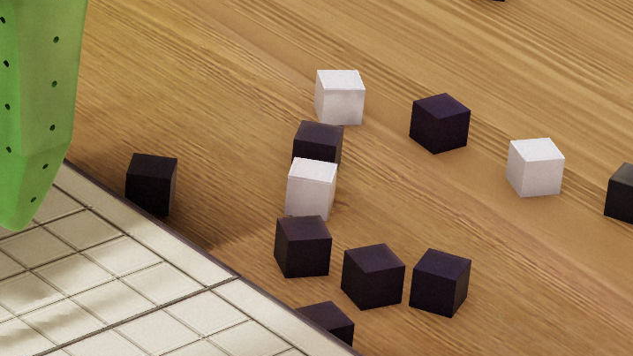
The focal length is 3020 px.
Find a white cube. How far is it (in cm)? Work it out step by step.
Location: (536, 176)
Edge pixels: (532, 138), (537, 195)
Size in pixels = √((537 - 532)² + (195 - 138)²) = 57 px
True size ≈ 1.5 cm
Distance = focal length · true size / size in pixels = 3020 · 1.5 / 57 = 79.5 cm
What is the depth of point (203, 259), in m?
0.680
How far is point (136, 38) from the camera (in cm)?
80.5
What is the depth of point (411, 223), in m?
0.736
